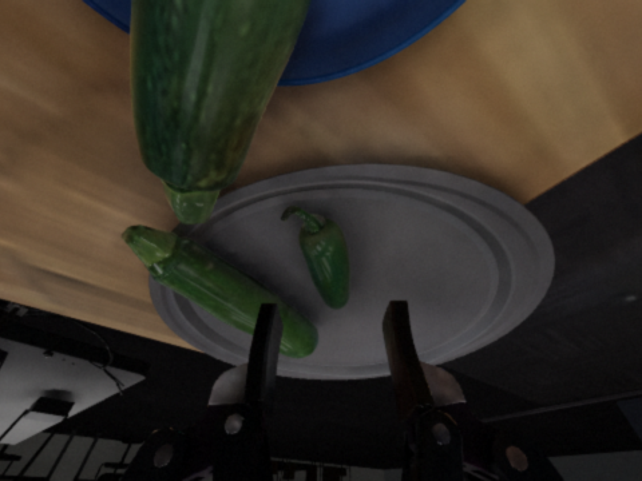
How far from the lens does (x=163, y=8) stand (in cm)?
6.3

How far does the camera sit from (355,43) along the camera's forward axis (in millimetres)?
106

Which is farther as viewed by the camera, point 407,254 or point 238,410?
point 407,254

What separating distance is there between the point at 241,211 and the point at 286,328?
10.9 centimetres

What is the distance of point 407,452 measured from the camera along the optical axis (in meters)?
0.09

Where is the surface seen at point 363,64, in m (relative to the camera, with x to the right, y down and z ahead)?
(0.016, -0.066, 0.099)

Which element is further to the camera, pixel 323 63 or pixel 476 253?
pixel 476 253

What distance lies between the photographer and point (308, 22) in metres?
0.11

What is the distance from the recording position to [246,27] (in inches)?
2.62

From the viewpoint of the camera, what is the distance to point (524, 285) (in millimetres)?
211

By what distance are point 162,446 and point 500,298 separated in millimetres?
260

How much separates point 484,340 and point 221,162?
1.024ft

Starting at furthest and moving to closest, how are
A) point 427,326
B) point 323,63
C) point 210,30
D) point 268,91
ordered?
point 427,326
point 323,63
point 268,91
point 210,30

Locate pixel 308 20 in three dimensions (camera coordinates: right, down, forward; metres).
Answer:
(-0.005, -0.088, 0.106)

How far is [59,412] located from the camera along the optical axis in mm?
458

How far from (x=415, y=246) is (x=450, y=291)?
7.4cm

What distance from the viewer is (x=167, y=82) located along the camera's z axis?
0.07 metres
